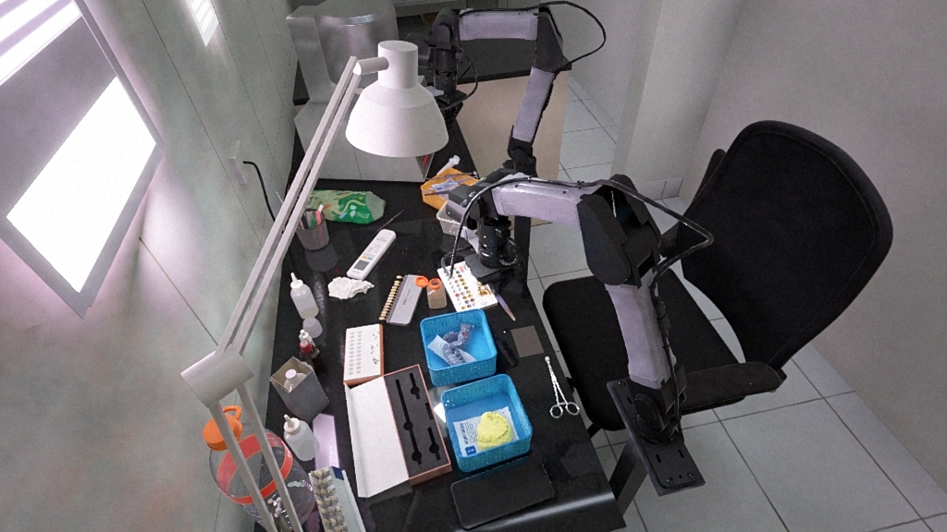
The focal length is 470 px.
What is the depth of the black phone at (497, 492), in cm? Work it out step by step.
True span ≈ 16.0 cm
Opposite edges: (456, 508), (547, 474)
Span in pixels = √((547 - 456)² + (508 - 474)²) = 97 px
Depth = focal length × true span / span in pixels = 470 × 16.0 / 97 = 77.5 cm
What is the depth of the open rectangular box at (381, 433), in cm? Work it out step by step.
True span ≈ 15.1 cm
Opposite edges: (351, 441), (436, 419)
Span in pixels = √((436 - 351)² + (441 - 419)²) = 88 px
Depth = focal length × true span / span in pixels = 470 × 15.1 / 88 = 80.6 cm
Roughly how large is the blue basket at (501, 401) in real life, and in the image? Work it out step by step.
True span ≈ 14.1 cm
Opposite edges: (475, 381), (499, 461)
Span in pixels = √((499 - 475)² + (461 - 381)²) = 84 px
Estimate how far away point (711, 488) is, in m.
1.484
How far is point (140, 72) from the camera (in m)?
0.752
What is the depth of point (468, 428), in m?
0.850
